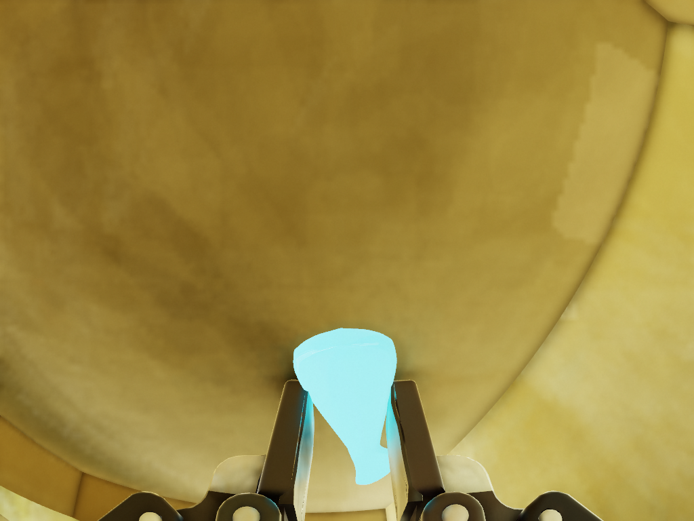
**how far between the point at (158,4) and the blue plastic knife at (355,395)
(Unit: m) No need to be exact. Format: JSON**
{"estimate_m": 0.09}

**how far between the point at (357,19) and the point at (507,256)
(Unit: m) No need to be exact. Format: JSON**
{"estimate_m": 0.05}

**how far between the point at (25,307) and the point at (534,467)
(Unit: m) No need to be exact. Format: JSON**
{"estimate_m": 0.18}

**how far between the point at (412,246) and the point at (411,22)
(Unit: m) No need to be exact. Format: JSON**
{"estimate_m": 0.04}

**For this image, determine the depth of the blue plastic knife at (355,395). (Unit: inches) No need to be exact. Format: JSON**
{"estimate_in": 3}

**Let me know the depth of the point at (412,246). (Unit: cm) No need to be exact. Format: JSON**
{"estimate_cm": 6}

